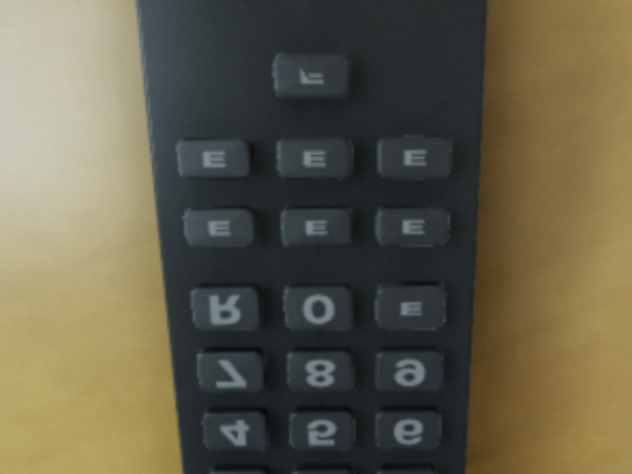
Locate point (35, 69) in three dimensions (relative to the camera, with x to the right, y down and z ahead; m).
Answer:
(-0.052, -0.031, 0.096)

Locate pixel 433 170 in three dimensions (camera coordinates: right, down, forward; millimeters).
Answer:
(17, -9, 66)

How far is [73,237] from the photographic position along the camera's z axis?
103 millimetres

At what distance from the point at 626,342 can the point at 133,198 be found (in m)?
0.107

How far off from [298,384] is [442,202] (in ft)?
0.119

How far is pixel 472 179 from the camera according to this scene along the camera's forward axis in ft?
0.222

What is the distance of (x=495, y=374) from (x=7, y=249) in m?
0.105

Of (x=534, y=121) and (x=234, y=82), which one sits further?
(x=534, y=121)

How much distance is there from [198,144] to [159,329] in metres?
0.051

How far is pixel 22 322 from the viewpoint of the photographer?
10.8 cm

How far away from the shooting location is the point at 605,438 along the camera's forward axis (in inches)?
3.95

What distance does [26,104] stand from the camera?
9.8 cm

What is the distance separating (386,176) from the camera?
6.7cm

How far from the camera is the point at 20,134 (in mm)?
99

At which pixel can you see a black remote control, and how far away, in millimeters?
(348,221), 69 millimeters

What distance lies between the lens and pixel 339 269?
72 mm

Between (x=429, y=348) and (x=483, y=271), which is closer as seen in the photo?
(x=429, y=348)
